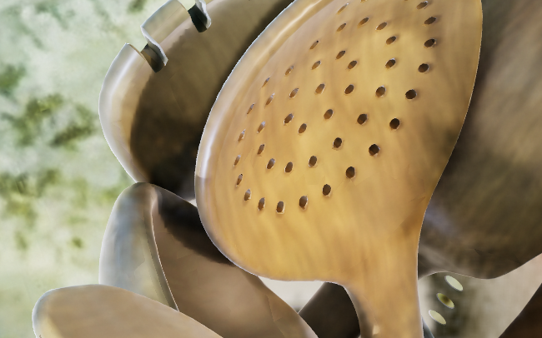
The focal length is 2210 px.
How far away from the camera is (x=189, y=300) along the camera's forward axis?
50.6cm

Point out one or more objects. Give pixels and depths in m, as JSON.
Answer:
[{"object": "slotted spoon", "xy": [393, 59], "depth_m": 0.489}]

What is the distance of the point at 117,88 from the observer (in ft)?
1.533

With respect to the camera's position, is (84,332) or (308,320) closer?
(84,332)

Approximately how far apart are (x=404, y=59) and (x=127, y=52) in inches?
2.57

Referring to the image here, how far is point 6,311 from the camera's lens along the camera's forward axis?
686mm

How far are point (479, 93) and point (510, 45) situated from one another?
1.3cm

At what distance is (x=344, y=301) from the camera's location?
0.579 metres

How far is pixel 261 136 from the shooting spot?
1.539 ft

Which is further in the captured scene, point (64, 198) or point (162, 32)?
point (64, 198)

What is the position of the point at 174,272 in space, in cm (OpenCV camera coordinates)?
(-2.2, 2.4, 50.3)

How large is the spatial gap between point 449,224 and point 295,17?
0.099m

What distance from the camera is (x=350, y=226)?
503 millimetres

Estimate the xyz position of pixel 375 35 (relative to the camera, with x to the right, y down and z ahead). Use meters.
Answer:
(0.023, -0.029, 0.476)

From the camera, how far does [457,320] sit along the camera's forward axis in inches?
25.82

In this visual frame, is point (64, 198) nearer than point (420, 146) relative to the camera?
No

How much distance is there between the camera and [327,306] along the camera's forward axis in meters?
0.583

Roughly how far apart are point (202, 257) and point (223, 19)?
2.38 inches
